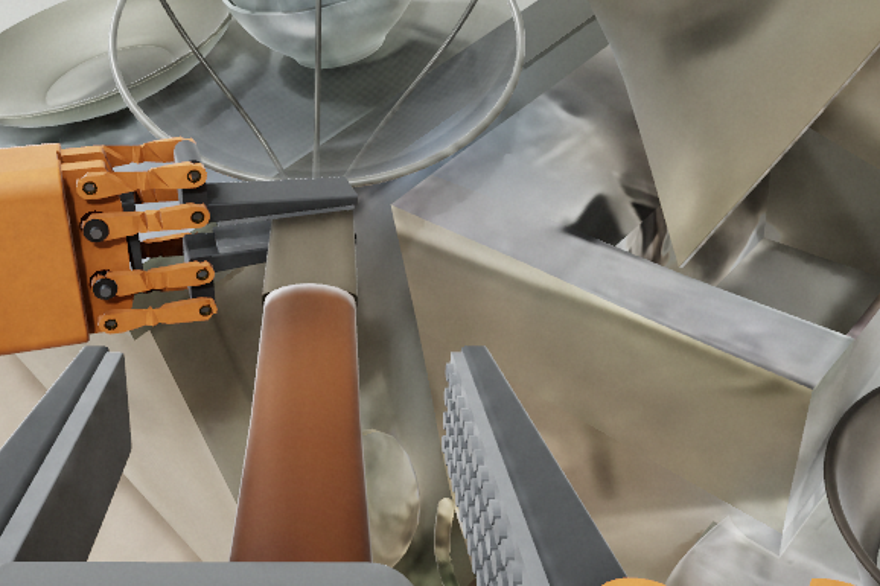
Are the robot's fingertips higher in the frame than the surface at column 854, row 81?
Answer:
No.
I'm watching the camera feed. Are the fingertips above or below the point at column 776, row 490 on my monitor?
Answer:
Above.
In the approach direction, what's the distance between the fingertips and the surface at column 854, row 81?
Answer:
~23.5 cm.
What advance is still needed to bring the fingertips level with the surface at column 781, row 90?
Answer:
~20.2 cm.
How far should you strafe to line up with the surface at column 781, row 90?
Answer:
19.3 cm to the right.
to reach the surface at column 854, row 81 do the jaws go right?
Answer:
Yes.
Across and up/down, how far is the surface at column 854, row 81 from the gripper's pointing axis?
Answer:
24.2 cm to the right and 2.9 cm up.
